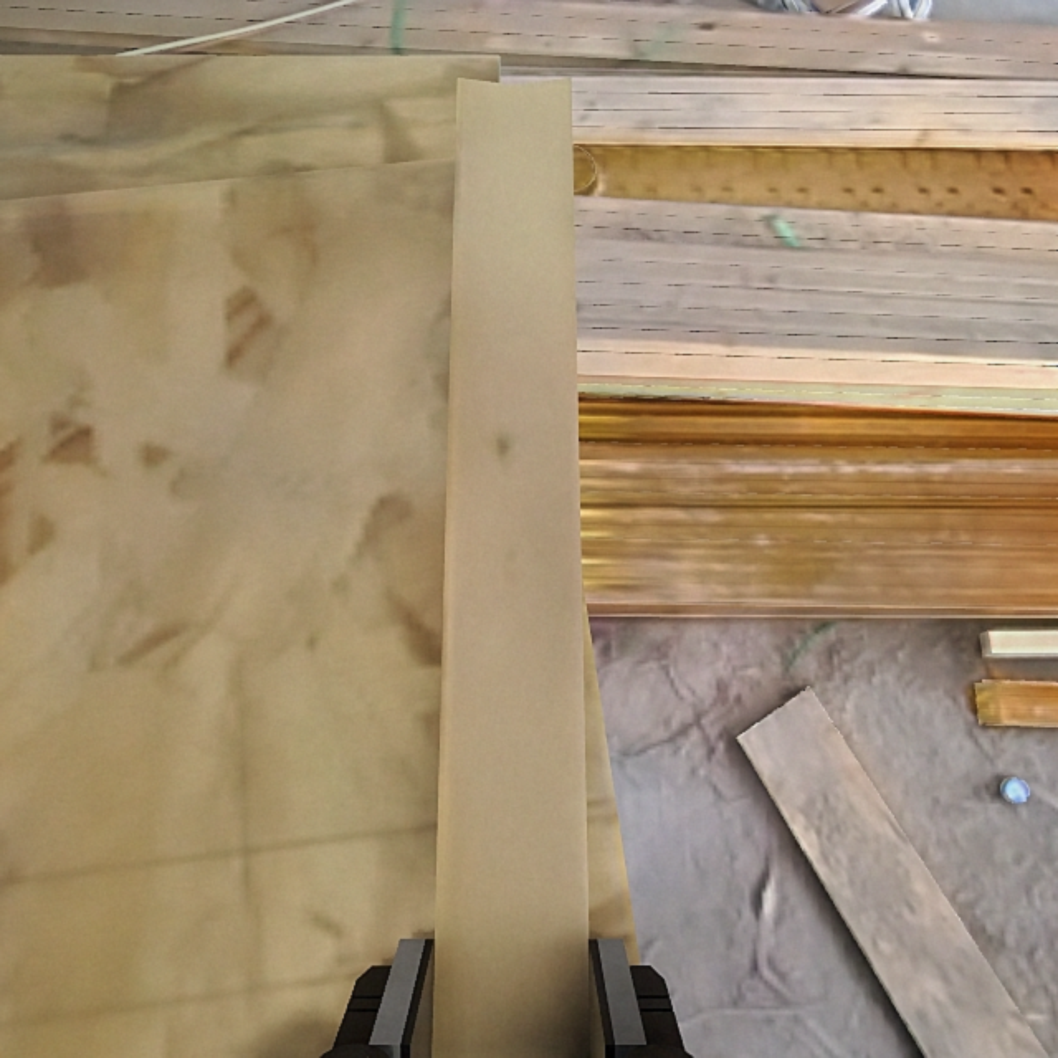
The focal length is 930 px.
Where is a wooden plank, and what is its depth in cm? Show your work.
Pixel: (865, 840)
Edges: (846, 925), (928, 872)
Apparent size = sqrt((928 - 846)**2 + (925 - 872)**2) = 98 px
Real size ~ 10.7 cm
Distance = focal length * real size / apparent size = 930 * 10.7 / 98 = 101.5 cm
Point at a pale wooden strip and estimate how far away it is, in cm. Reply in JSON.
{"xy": [519, 944], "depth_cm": 18.4}
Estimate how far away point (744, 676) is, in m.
1.064
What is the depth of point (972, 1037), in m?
0.948
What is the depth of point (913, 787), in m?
1.032
